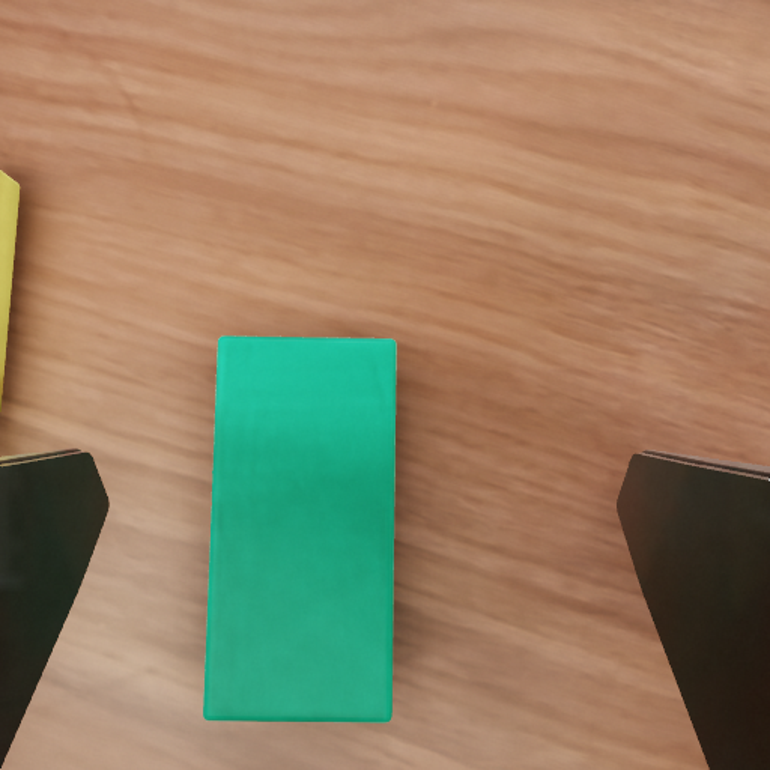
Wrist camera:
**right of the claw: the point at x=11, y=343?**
Nope

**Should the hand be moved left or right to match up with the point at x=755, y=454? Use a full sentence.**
The side of the gripper that the point at x=755, y=454 is on is the right.

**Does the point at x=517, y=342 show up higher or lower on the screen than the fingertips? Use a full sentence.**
The point at x=517, y=342 is higher in the image.

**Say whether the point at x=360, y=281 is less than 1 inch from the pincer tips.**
Nope

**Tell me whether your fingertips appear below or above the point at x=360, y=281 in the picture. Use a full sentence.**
In the picture, the fingertips are below the point at x=360, y=281.

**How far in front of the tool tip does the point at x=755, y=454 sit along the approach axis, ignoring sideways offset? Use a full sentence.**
The forward offset of the point at x=755, y=454 from the gripper's fingertips along the tool axis is 3.1 centimeters.

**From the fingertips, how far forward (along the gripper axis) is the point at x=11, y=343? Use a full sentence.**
The forward offset of the point at x=11, y=343 from the gripper's fingertips along the tool axis is 4.6 centimeters.

